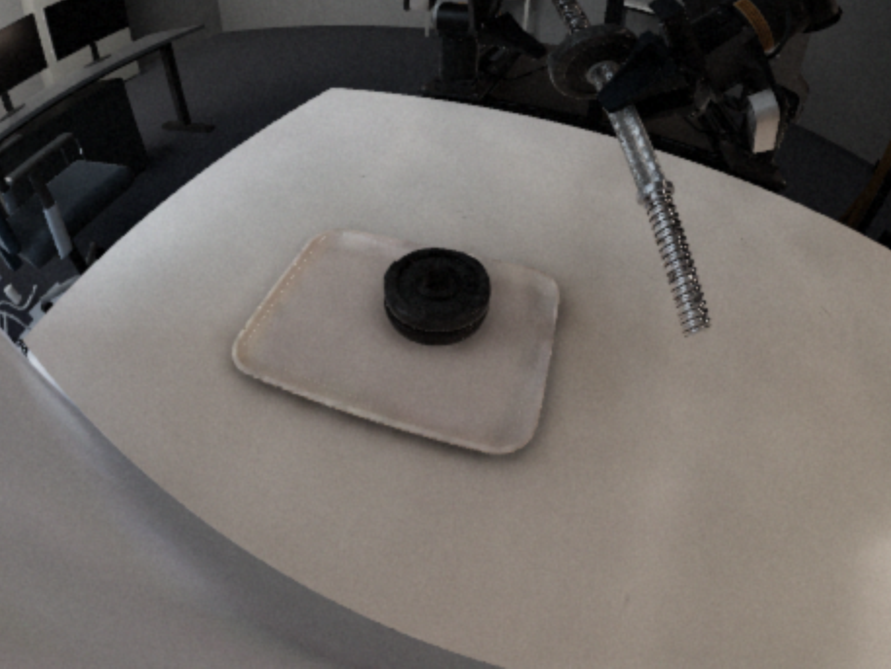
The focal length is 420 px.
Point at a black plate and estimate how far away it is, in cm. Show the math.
Position in the image: (439, 307)
Opposite edges: (384, 289), (491, 289)
Apparent span = 491 - 384 = 107 px
True span ≈ 9.0 cm
Distance from the camera = focal length · true span / apparent span = 420 · 9.0 / 107 = 35.3 cm
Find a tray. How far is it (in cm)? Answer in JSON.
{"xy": [346, 363], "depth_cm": 33.5}
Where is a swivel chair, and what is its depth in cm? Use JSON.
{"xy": [49, 236], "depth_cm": 88.4}
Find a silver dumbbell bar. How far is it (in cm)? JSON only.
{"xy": [646, 162], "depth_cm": 29.3}
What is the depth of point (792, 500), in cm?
24.4
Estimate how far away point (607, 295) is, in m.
0.403
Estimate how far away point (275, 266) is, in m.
0.419
